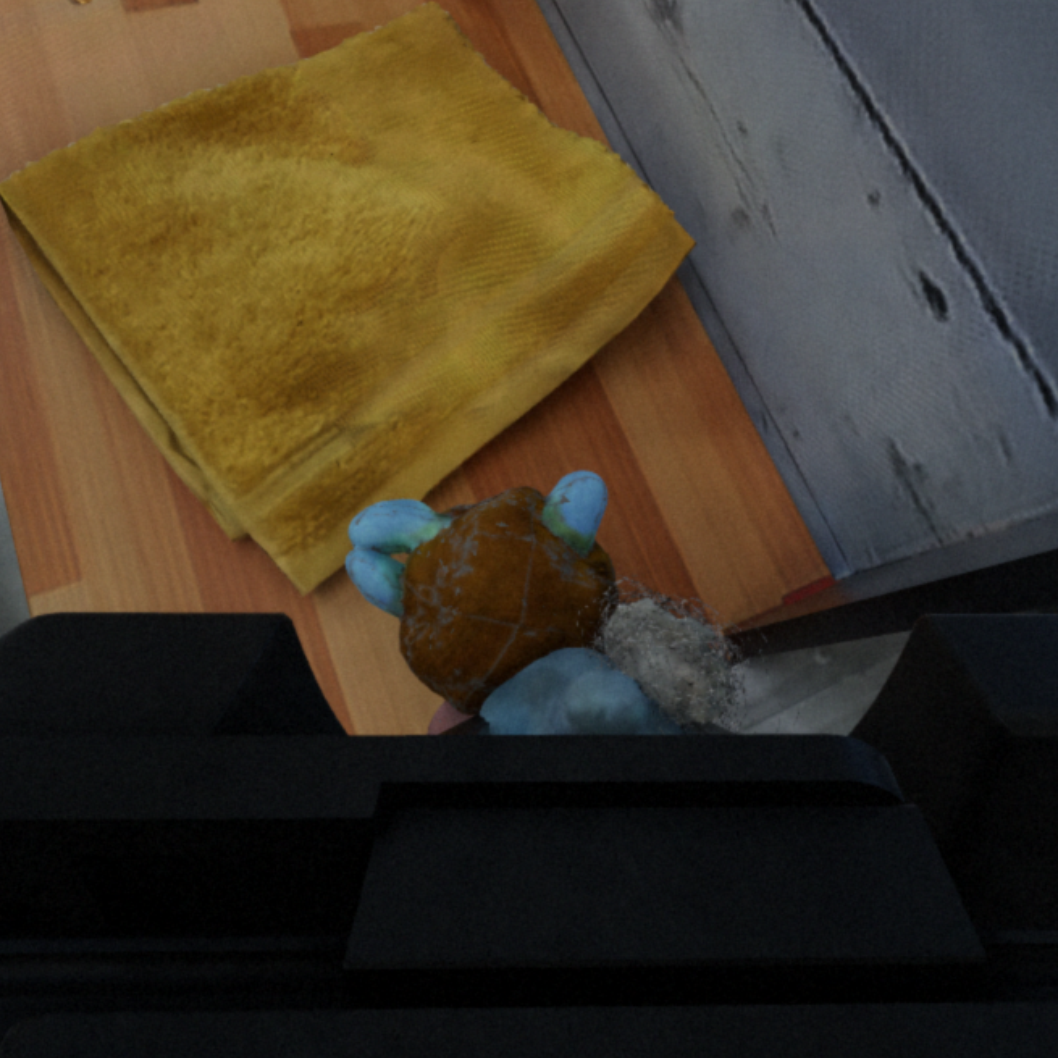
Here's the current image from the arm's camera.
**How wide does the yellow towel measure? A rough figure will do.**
18 centimetres.

